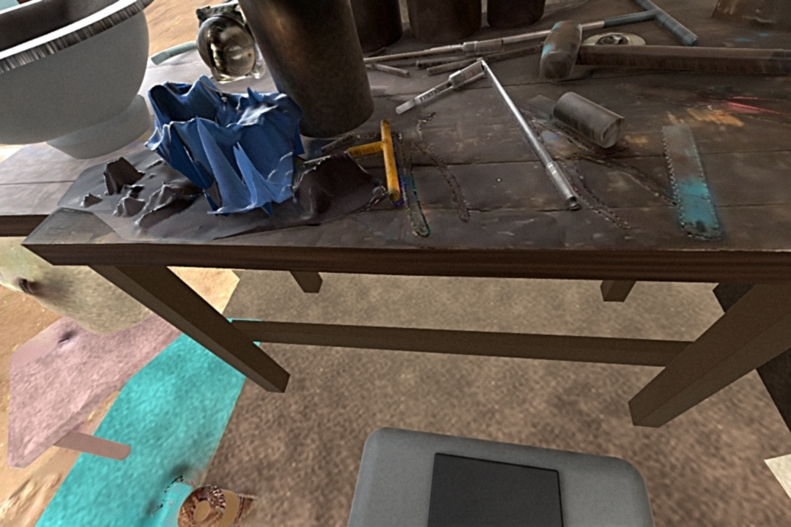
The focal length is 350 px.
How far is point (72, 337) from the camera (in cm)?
84.9
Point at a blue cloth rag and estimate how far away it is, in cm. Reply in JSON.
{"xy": [222, 149], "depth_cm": 29.7}
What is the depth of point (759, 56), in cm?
31.0
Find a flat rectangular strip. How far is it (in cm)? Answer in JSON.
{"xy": [699, 207], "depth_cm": 23.4}
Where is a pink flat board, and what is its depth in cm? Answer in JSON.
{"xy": [61, 356], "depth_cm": 81.9}
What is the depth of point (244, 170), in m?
0.275
